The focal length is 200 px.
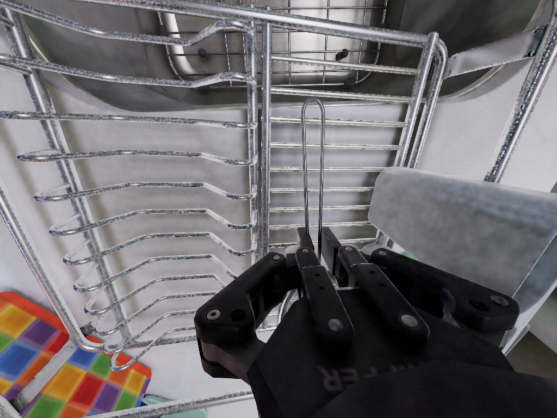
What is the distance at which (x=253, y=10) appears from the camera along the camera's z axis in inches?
5.01

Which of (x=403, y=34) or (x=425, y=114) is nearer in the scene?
(x=403, y=34)

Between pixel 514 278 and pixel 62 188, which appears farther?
pixel 62 188

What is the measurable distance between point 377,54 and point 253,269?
419 mm

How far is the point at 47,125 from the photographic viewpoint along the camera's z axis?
13.3cm

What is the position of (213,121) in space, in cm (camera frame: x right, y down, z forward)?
(-4.2, -5.6, 12.9)

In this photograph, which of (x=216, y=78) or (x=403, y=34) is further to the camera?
(x=403, y=34)

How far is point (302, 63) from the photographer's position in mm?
146

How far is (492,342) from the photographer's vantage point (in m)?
0.073

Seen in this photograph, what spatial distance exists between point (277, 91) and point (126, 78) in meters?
0.100

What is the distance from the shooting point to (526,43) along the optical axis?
0.120m

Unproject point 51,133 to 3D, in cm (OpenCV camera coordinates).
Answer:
(-15.3, -5.1, 13.5)

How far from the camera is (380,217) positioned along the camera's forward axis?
0.186 m

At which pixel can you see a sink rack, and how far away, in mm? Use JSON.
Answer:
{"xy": [203, 53], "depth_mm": 315}

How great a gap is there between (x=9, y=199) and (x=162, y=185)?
10.7 centimetres

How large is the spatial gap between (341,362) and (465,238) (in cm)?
11.3

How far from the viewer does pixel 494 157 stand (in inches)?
5.33

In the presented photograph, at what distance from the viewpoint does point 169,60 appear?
31.8 cm
